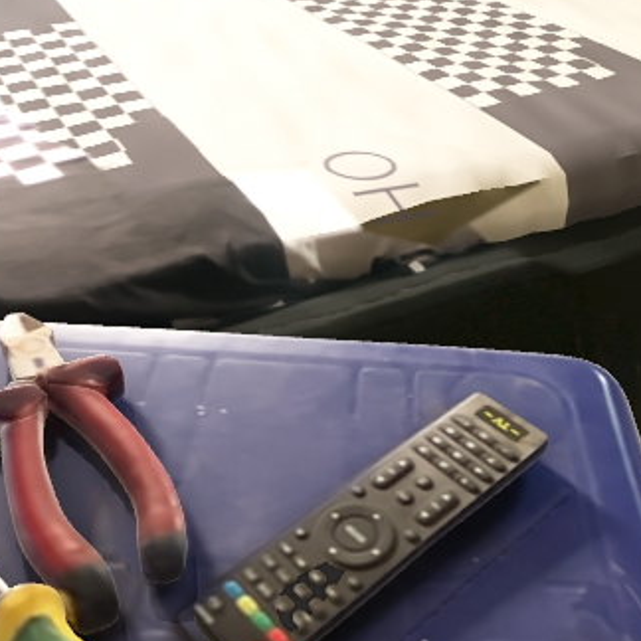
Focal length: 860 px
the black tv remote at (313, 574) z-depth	31.7 centimeters.
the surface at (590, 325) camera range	99.5 centimeters.
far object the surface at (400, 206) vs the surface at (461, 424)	The surface at (400, 206).
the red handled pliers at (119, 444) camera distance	37.3 centimeters.
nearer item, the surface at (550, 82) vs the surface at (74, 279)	The surface at (74, 279).
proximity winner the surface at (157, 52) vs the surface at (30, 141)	The surface at (30, 141).
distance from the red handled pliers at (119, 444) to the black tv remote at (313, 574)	10.7 centimeters.
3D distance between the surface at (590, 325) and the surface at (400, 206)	27.8 centimeters.
